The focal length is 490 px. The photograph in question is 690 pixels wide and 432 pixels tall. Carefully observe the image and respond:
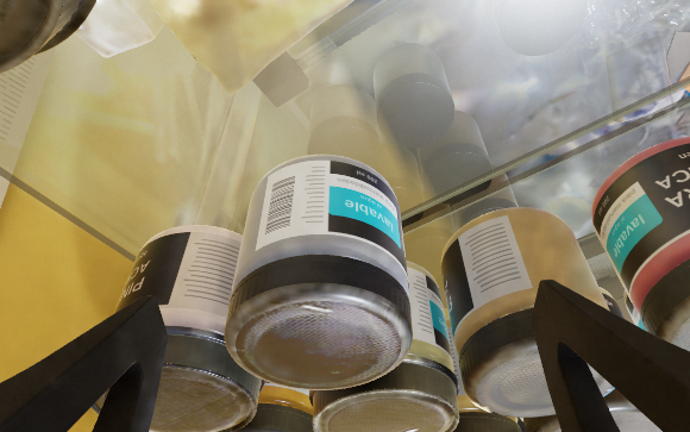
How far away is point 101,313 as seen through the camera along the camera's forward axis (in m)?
0.26

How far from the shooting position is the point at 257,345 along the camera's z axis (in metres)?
0.18

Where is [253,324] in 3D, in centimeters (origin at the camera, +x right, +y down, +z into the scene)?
(-3.0, 3.6, 16.6)

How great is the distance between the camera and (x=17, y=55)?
101 mm

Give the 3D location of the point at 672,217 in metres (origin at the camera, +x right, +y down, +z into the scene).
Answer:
(0.124, 0.001, 0.179)

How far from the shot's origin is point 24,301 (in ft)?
0.75

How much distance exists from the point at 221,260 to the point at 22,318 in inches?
3.54

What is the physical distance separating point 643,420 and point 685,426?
0.634 ft

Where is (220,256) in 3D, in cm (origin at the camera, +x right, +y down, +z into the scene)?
(-5.5, 1.8, 22.4)

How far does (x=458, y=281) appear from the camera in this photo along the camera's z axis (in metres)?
0.22

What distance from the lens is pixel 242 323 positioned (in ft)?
0.55

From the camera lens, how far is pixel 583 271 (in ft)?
0.67

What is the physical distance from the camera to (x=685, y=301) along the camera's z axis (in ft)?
0.54

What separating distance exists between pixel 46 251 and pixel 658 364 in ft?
0.85

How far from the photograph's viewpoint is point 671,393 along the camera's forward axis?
0.228 ft

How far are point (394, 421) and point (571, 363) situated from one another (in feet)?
0.43
